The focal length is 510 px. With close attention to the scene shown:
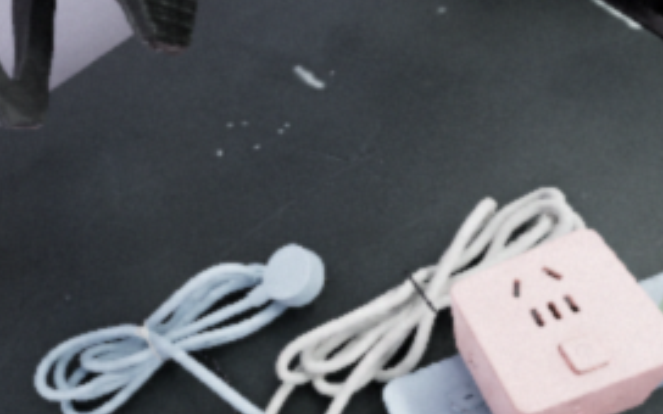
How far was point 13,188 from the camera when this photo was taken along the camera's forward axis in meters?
0.497

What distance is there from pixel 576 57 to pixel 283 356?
10.99 inches

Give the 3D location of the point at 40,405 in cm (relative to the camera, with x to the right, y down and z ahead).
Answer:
(-22.0, 14.9, 33.4)

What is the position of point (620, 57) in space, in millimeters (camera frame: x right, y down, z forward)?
(178, -86, 376)

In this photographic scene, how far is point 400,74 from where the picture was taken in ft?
1.399

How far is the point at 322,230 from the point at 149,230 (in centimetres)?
15.1

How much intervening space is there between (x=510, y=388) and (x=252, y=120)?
32.6cm

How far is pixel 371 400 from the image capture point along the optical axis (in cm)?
27.8

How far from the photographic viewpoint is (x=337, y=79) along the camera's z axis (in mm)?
445

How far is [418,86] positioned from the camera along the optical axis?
41.4 cm

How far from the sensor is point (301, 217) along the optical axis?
37.1 cm

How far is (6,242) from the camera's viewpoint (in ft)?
1.486

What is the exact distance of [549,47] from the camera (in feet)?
1.308

